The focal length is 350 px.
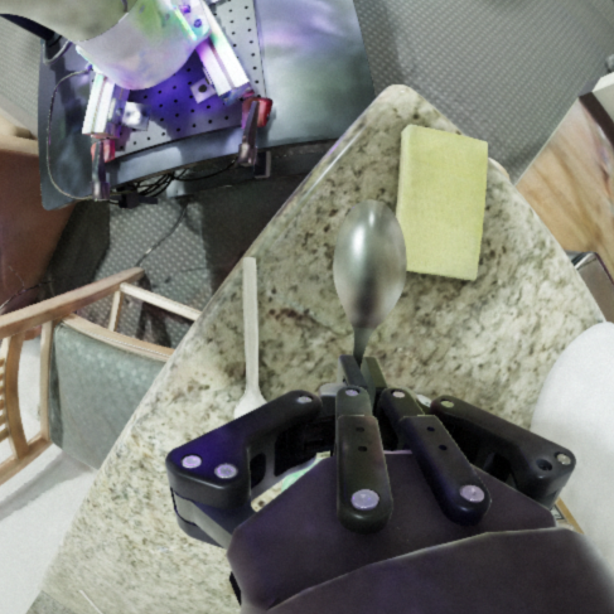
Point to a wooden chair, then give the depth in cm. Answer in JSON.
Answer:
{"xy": [102, 401], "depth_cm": 67.8}

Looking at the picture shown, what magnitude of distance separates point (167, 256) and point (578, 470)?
4.387 feet

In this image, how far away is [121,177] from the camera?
1.578 ft

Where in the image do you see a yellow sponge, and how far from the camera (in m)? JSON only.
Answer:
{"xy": [454, 212], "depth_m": 0.244}

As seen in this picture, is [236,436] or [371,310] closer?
[236,436]

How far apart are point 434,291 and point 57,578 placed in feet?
2.88

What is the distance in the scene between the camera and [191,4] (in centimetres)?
34.3

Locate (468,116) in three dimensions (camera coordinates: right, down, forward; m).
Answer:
(0.619, -0.734, 1.090)

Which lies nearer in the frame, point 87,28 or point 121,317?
point 87,28

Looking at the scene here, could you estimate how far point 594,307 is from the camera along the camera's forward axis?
275mm

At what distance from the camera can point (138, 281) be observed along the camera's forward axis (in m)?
1.27

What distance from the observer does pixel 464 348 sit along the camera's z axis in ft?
0.95

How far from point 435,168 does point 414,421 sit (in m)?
0.21

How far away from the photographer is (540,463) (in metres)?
0.08

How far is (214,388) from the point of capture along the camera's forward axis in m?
0.30

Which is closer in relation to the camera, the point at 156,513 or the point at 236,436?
the point at 236,436

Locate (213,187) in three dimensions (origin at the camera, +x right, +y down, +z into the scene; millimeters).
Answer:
(-309, -410, 1096)

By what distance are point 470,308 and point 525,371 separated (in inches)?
3.72

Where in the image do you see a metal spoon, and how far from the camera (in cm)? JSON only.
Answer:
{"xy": [363, 260], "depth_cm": 13.9}

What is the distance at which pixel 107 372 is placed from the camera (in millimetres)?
677
